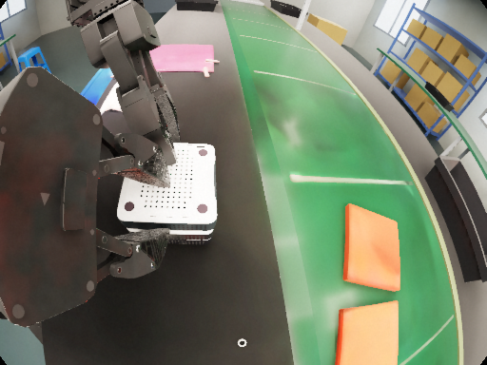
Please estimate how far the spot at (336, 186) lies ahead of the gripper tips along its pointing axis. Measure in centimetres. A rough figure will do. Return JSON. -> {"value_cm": 18}
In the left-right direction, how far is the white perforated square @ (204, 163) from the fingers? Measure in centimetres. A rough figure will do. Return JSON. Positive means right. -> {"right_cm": 3}
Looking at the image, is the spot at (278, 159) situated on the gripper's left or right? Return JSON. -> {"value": "right"}
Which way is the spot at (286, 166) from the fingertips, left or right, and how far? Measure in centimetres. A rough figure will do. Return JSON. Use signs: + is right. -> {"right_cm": 14}
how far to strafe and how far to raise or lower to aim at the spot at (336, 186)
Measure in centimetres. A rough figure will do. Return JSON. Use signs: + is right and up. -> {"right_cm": 24, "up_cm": 4}
